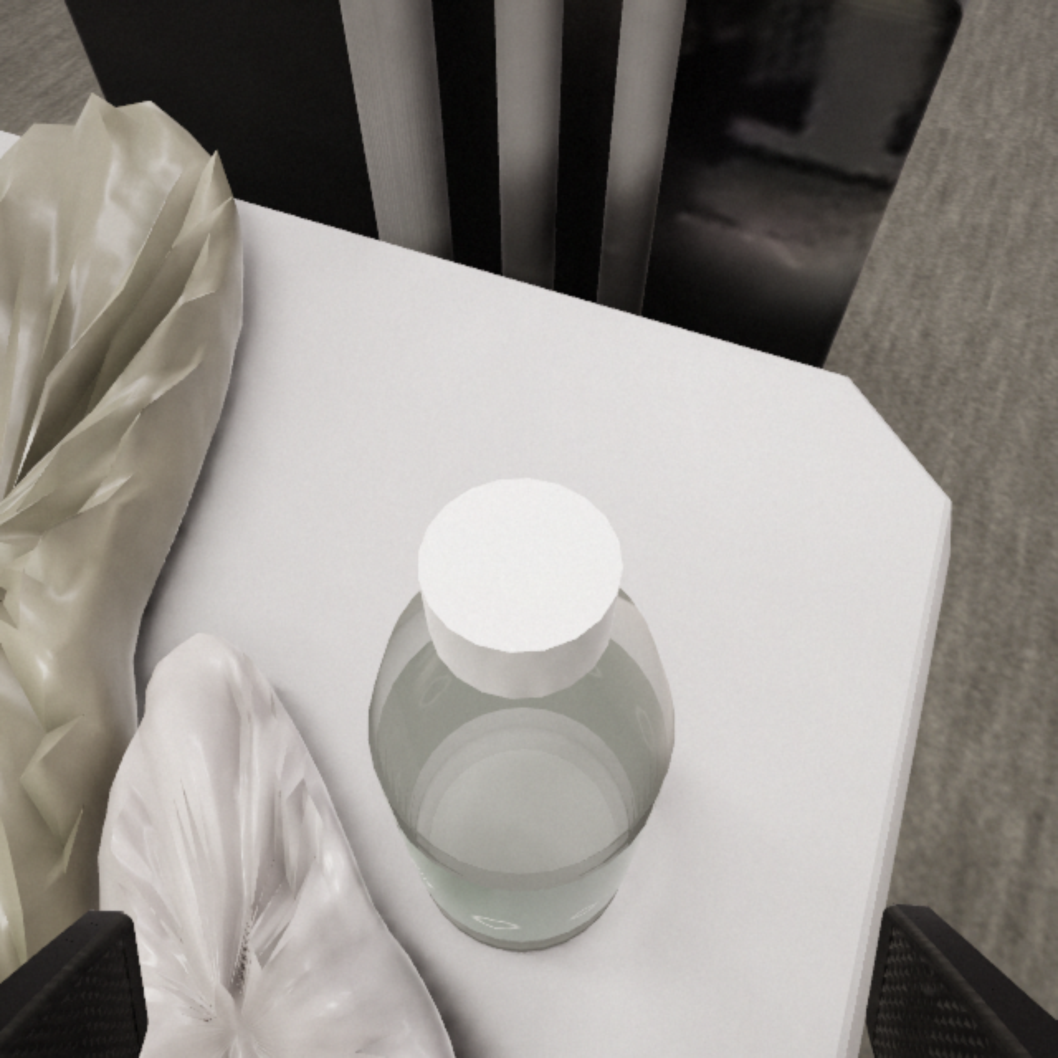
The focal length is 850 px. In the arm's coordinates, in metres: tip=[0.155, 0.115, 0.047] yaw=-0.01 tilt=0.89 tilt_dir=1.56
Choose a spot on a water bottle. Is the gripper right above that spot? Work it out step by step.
Water bottle: pixel (552, 652)
Spot straight below the gripper: (516, 1033)
Error right in the picture ~ 0.006 m
Error up in the picture ~ 0.036 m
Picture right, in the arm's axes = (cos(yaw), sin(yaw)) = (cos(-0.01), sin(-0.01)) = (1.000, -0.010)
Picture up, in the arm's axes = (-sin(yaw), cos(yaw)) = (0.010, 1.000)
Move = error right * picture right + error up * picture up = 0.006 * (1.000, -0.010) + 0.036 * (0.010, 1.000) = (0.006, 0.036) m
Goal = tip + move = (0.155, 0.115) + (0.006, 0.036) = (0.161, 0.151) m
Distance to move = sqrt(0.006**2 + 0.036**2) = 0.036 m
Lined up (within 0.02 m)? 0.036 >= 0.02, so no
